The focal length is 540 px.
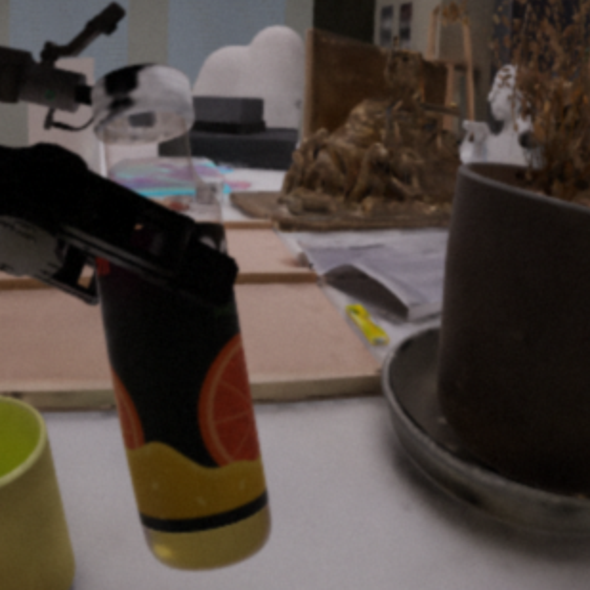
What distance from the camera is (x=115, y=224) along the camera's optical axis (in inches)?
6.32

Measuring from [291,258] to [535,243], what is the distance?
536mm

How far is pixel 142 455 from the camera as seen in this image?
0.179 m

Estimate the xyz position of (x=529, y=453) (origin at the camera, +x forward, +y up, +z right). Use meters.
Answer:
(0.319, -0.101, 0.153)

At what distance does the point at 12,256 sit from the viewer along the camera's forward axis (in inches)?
6.94

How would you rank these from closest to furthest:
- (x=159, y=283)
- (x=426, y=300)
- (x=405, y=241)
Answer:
(x=159, y=283) < (x=426, y=300) < (x=405, y=241)

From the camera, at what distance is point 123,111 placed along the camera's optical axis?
0.609 ft

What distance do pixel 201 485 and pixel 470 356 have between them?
22.5cm

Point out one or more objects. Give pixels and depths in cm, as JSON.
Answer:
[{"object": "brown sculpture", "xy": [350, 96], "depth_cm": 111.8}, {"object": "yellow green mug", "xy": [23, 566], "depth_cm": 20.6}]

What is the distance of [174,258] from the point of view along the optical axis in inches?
6.22

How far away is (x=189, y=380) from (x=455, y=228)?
24.1cm

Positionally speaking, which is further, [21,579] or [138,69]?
[21,579]

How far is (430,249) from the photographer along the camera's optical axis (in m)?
0.884

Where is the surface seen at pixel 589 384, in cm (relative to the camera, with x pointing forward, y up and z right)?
(28.2, -5.1, 17.2)

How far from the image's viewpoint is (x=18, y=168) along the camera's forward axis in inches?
5.87

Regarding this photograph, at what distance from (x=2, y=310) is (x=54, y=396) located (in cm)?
23.0

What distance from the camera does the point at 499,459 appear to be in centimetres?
33.9

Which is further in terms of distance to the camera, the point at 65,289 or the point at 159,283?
the point at 65,289
